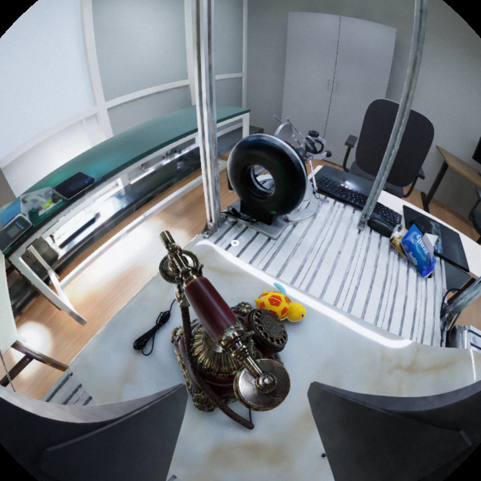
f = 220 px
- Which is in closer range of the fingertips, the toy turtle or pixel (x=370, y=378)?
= toy turtle
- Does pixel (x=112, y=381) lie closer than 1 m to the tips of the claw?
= Yes
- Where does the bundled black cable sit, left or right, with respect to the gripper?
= left
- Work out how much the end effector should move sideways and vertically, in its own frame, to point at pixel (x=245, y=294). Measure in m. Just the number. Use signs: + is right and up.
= 0.008, -0.157
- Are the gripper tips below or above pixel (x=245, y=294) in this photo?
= Below
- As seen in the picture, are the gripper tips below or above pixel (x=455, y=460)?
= Above
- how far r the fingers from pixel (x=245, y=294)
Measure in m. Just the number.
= 0.405
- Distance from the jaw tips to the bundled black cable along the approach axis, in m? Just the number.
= 0.248
